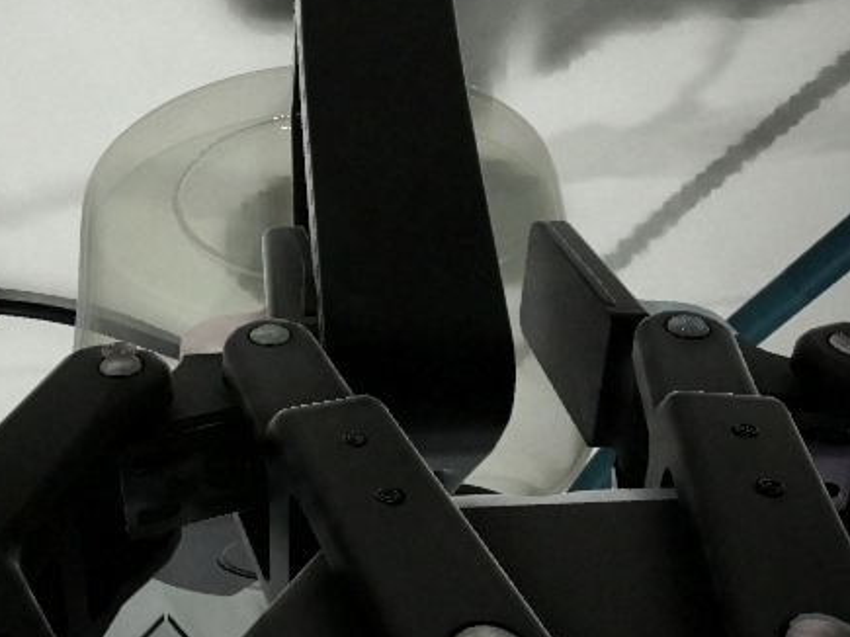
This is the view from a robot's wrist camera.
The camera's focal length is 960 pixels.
Q1. If I wanted my jaws lined up with the teal cable at (x=823, y=270), how far would I slide sideways? I need it in inches.
A1. Right 3.5 inches

Q2. Operator question: how far should I jog the arm left/right and up/down to center on the surface at (x=176, y=22)? I need it in inches.
A2. Left 1.7 inches, up 1.3 inches

Q3. How far ahead of your fingertips is the teal cable at (x=823, y=270), counting only the way the gripper faces? I need it in inches.
A3. Roughly 0.9 inches

Q4. How far ahead along the tool axis is the surface at (x=176, y=22) from the TCP? I need it in inches.
A4. Roughly 2.2 inches

Q5. In camera terms, does the TCP go up or down to point at the teal cable at (x=823, y=270)?
A5. Down

